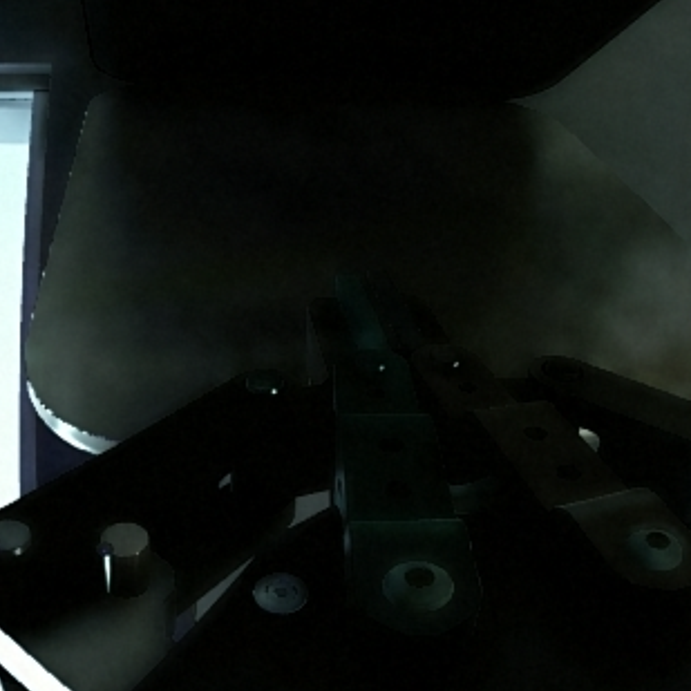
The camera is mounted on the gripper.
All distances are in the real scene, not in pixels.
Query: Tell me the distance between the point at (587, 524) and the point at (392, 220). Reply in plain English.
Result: Around 16 centimeters.
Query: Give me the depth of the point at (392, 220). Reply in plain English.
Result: I'd estimate 23 centimeters.
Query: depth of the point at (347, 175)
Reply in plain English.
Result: Around 25 centimeters.
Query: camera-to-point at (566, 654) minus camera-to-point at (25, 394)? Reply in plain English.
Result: Close to -39 centimeters.
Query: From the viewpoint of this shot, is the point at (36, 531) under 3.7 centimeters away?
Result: No.
